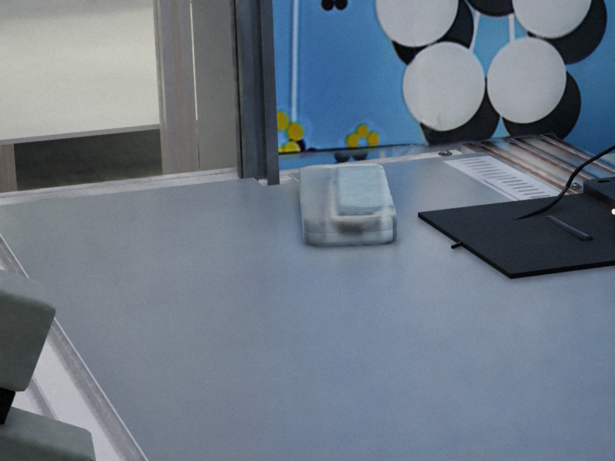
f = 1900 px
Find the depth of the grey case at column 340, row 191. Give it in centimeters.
148 centimetres

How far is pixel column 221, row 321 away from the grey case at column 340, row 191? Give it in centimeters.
27 centimetres

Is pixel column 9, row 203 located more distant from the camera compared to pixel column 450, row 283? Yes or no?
Yes

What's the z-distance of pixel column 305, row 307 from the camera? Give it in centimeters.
127 centimetres

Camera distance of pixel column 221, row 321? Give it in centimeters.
125 centimetres

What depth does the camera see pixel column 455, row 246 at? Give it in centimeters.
139 centimetres

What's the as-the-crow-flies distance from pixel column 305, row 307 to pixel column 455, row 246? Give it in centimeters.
17 centimetres

